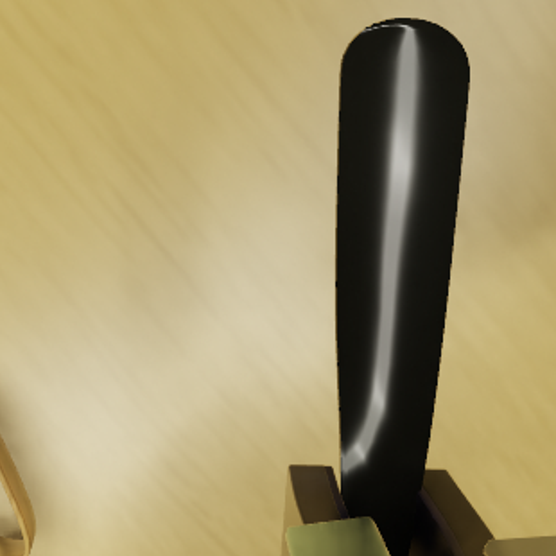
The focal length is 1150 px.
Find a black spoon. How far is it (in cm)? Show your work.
Position in the image: (424, 72)
Opposite edges: (335, 297), (448, 301)
Apparent size = sqrt((448 - 335)**2 + (301 - 297)**2) = 113 px
Real size ~ 1.5 cm
Depth = focal length * real size / apparent size = 1150 * 1.5 / 113 = 15.3 cm
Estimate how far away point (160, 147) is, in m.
0.235
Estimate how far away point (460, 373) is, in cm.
25.0
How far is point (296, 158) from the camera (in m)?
0.236
